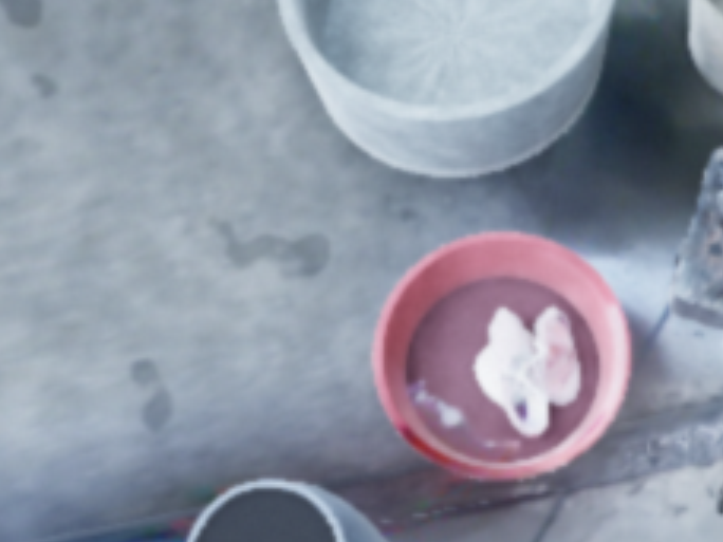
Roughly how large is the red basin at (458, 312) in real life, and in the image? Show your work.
True size ≈ 53.1 cm
Edge pixels: (412, 445), (591, 266)
Size in pixels = √((591 - 412)² + (445 - 266)²) = 253 px
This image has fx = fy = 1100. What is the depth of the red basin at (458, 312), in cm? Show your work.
Distance from the camera = focal length · true size / size in pixels = 1100 · 53.1 / 253 = 230.9 cm
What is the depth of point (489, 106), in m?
2.274
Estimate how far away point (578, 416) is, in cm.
235.0
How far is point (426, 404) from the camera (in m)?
2.377
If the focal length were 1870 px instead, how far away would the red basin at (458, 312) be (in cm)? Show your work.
Distance from the camera = focal length · true size / size in pixels = 1870 · 53.1 / 253 = 392.5 cm
